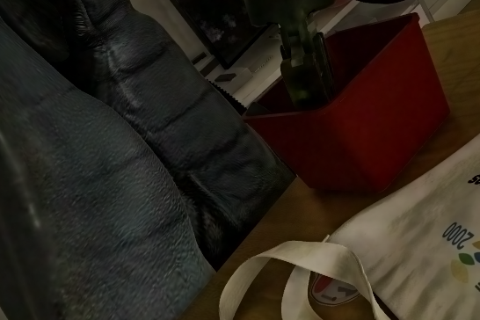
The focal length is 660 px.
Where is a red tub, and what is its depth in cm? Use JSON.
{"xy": [376, 134], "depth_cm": 52.3}
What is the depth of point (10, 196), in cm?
55.0
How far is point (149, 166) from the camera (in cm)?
58.1
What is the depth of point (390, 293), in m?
0.41
